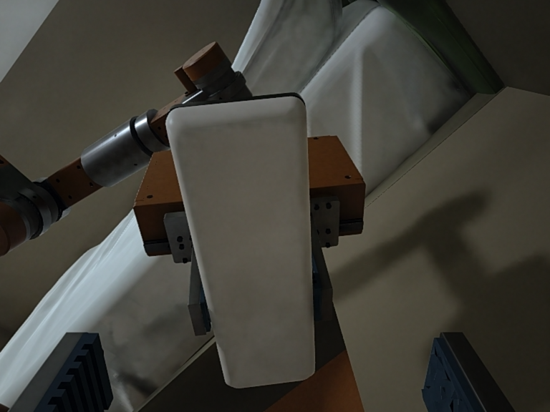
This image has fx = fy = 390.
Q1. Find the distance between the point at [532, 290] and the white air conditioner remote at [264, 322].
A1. I'd say 26.9 centimetres.

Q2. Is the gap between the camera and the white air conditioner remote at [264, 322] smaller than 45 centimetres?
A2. Yep.

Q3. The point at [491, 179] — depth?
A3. Close to 47.3 centimetres.

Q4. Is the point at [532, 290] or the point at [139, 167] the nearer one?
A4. The closer one is the point at [532, 290].

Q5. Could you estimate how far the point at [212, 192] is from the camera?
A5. Looks like 16.0 centimetres.

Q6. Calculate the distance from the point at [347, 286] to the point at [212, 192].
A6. Straight line: 42.0 centimetres.

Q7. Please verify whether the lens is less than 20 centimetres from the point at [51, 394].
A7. Yep.

